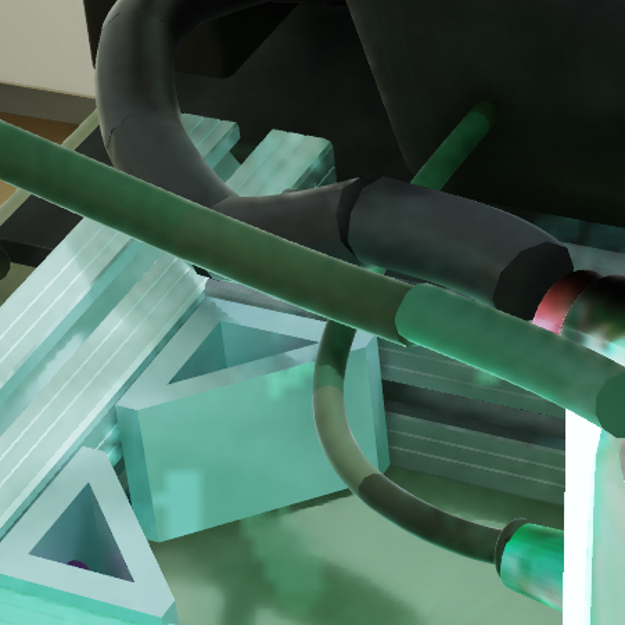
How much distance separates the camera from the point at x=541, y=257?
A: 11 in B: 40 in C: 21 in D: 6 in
C
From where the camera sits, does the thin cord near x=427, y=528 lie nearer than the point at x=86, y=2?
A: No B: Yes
B
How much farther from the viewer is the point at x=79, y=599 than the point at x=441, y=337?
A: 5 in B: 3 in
A
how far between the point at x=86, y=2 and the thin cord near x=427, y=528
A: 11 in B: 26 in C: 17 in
A
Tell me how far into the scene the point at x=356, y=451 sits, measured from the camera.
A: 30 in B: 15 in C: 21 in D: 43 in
C
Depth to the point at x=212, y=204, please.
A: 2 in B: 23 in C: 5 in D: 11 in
B
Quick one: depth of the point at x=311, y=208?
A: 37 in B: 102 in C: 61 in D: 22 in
D
